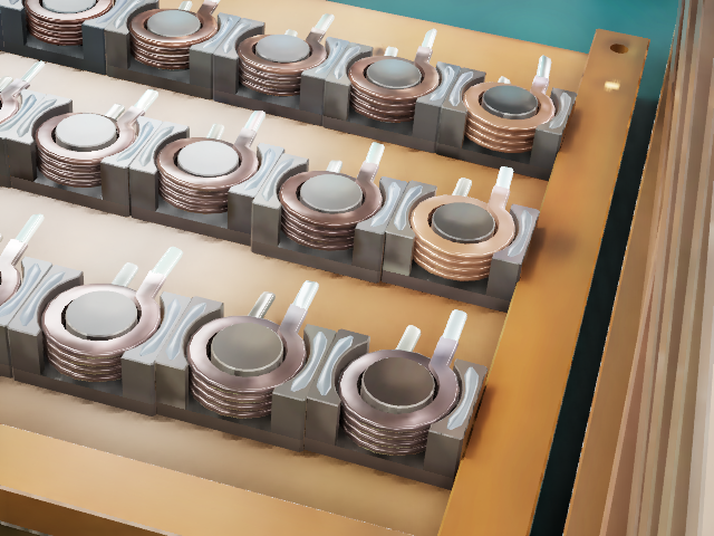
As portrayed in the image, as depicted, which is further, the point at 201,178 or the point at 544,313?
the point at 201,178

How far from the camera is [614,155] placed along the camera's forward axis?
360 millimetres

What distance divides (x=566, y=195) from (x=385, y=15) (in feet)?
0.379

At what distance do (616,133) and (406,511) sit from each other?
0.460ft

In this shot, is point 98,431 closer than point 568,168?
Yes

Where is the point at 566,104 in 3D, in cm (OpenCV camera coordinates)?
(5.6, -4.4, 36.8)

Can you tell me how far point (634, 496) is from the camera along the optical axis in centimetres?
23.2

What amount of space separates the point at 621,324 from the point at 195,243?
4.11 inches

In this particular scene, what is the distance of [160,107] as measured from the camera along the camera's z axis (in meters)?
0.382

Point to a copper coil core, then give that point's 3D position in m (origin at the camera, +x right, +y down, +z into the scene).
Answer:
(465, 259), at (0.025, -0.002, 0.318)

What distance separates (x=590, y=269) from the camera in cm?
32.2

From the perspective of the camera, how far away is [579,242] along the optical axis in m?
0.330

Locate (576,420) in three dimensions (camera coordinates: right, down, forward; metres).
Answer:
(0.050, 0.035, 0.315)

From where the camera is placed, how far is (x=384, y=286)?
32.9cm

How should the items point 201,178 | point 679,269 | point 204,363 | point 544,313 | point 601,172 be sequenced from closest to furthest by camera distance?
point 679,269
point 204,363
point 544,313
point 201,178
point 601,172

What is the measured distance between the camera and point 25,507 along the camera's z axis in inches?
10.23

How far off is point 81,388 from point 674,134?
145 millimetres

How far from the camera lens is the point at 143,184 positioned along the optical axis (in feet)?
1.095
